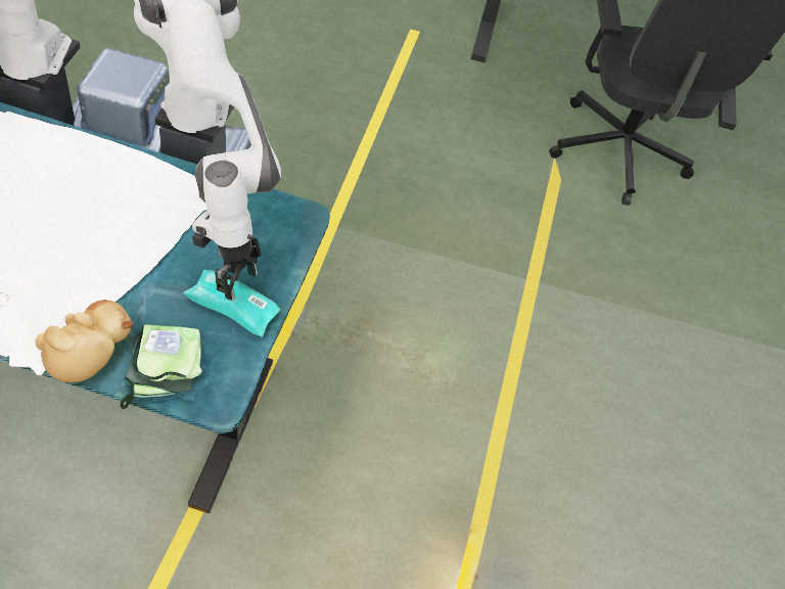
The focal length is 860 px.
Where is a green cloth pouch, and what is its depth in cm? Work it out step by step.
Position in the image: (150, 372)
Opposite edges: (128, 366), (201, 371)
Size in pixels = √((201 − 128)² + (371 − 366)²) = 73 px
Physical size ≈ 16.5 cm
Depth = focal length × physical size ÷ size in pixels = 860 × 16.5 ÷ 73 = 194.4 cm
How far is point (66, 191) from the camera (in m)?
2.212
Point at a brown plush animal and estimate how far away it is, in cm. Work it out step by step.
Position in the image: (77, 363)
Opposite edges: (45, 369), (126, 313)
Size in pixels = √((126 − 45)² + (369 − 313)²) = 98 px
Physical size ≈ 20.9 cm
Depth = focal length × physical size ÷ size in pixels = 860 × 20.9 ÷ 98 = 183.4 cm
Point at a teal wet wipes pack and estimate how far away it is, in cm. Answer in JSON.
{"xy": [255, 304], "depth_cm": 204.4}
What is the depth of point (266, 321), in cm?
205.2
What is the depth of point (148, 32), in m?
2.123
